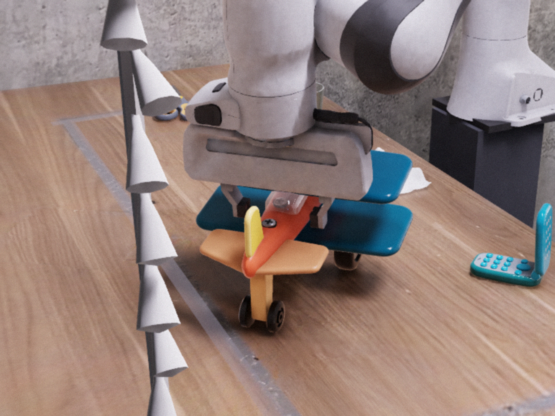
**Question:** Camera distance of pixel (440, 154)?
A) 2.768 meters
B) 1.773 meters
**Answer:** B

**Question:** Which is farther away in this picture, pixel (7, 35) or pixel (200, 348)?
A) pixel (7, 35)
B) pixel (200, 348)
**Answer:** A

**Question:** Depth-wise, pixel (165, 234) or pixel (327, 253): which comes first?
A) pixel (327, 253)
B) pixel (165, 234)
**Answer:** B

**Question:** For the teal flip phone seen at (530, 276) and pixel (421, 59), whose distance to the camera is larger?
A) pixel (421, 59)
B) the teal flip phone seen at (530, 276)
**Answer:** B

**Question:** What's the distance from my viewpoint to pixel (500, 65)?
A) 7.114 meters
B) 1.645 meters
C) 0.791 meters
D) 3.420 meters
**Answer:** B

